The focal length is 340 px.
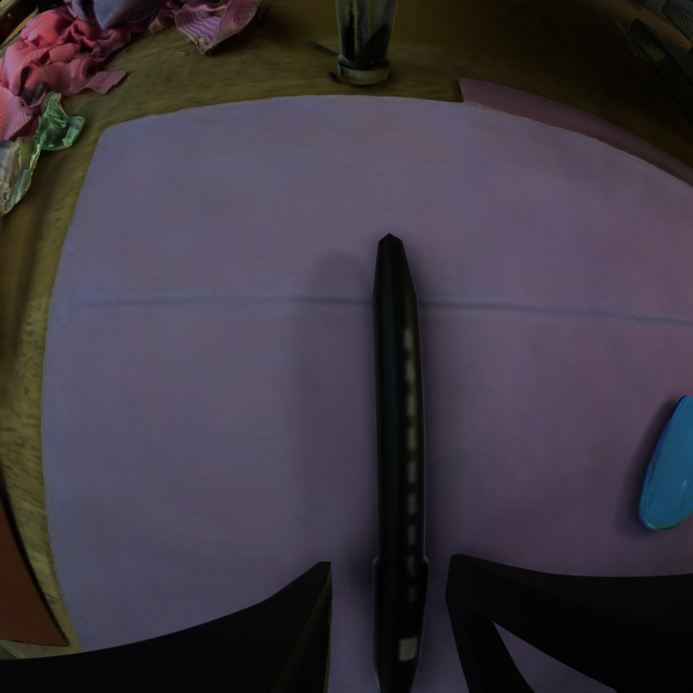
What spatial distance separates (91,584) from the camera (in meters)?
0.070

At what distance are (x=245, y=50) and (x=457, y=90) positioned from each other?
94 millimetres

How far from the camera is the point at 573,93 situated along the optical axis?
10.2 cm

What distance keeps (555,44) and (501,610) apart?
245 mm

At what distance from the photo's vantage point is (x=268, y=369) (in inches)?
3.18

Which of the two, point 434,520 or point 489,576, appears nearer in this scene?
point 489,576

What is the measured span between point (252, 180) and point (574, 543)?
14.6cm

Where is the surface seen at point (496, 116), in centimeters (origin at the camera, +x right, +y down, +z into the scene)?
(5.4, -8.2, 9.3)

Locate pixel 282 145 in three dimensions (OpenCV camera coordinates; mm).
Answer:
(-20, -62, 90)

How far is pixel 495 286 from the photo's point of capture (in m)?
0.084

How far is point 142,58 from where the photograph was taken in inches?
4.19

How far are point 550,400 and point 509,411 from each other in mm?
13

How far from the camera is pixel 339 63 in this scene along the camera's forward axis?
90mm

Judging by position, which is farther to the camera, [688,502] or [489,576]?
[688,502]

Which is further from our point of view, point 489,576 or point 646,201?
point 646,201

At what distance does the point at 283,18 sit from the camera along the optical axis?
108 millimetres

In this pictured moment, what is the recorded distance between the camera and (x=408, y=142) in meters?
0.090
